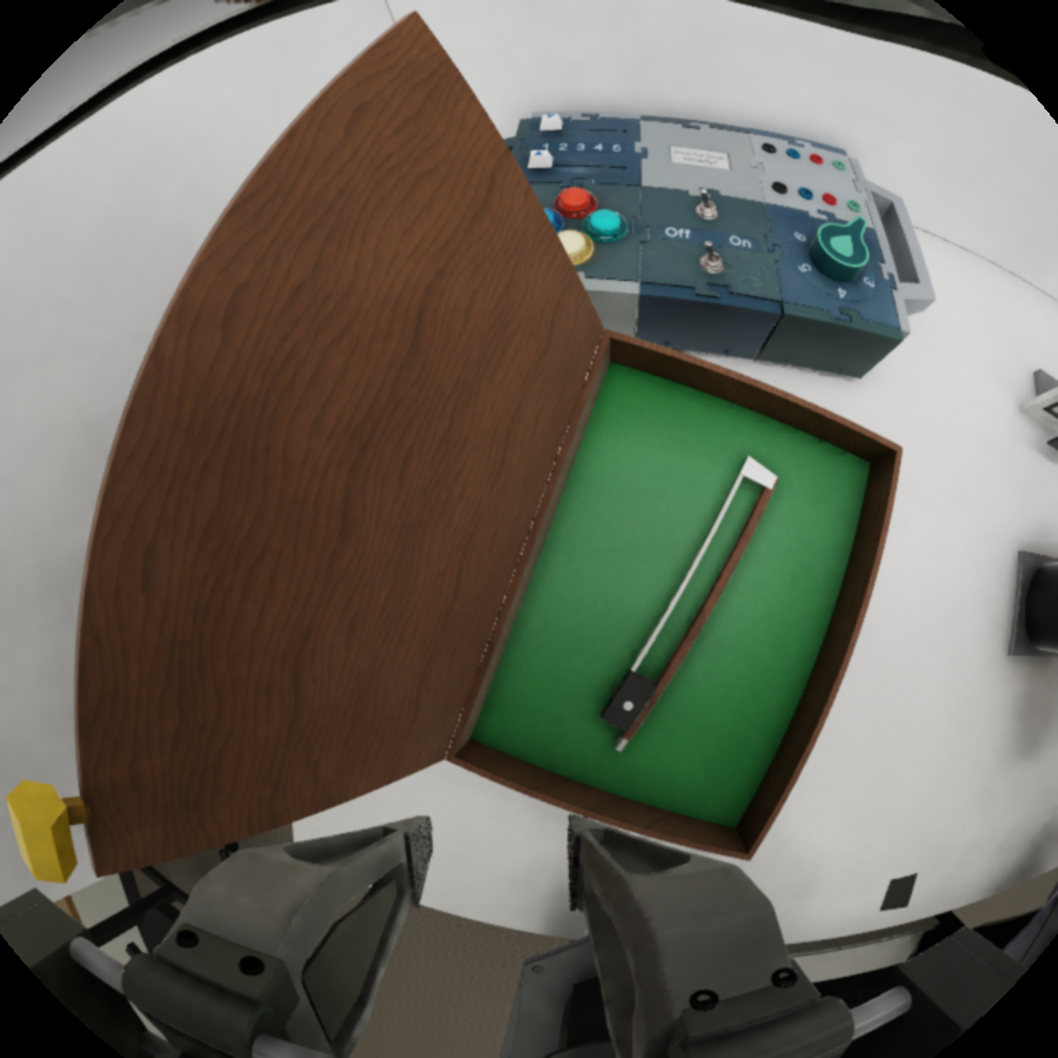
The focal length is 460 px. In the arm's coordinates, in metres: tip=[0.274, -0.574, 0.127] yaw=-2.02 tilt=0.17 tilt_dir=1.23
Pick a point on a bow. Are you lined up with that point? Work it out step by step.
Bow: at (635, 710)
Spot straight below the gripper: (560, 687)
Offset right in the image ≈ 0.048 m
Offset up in the image ≈ -0.011 m
Image right, in the arm's axes = (cos(yaw), sin(yaw)) = (cos(-2.02), sin(-2.02)) = (-0.434, -0.901)
Image up, in the arm's axes = (-sin(yaw), cos(yaw)) = (0.901, -0.434)
Move = offset right × image right + offset up × image up = 0.048 × (-0.434, -0.901) + (-0.011) × (0.901, -0.434) = (-0.031, -0.038) m
Target = tip + move = (0.274, -0.574) + (-0.031, -0.038) = (0.243, -0.612) m
Distance to move = √((-0.031)² + (-0.038)²) = 0.049 m
Lined up (within 0.02 m)? 0.049 ≥ 0.02, so no
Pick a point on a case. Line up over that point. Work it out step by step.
Case: at (368, 463)
Spot straight below the gripper: (560, 687)
Offset right in the image ≈ -0.044 m
Offset up in the image ≈ 0.111 m
Image right, in the arm's axes = (cos(yaw), sin(yaw)) = (cos(-2.02), sin(-2.02)) = (-0.434, -0.901)
Image up, in the arm's axes = (-sin(yaw), cos(yaw)) = (0.901, -0.434)
Move = offset right × image right + offset up × image up = -0.044 × (-0.434, -0.901) + 0.111 × (0.901, -0.434) = (0.119, -0.009) m
Target = tip + move = (0.274, -0.574) + (0.119, -0.009) = (0.393, -0.583) m
Distance to move = √(0.119² + (-0.009)²) = 0.119 m
Lined up before the move (within 0.02 m)? 0.119 ≥ 0.02, so no
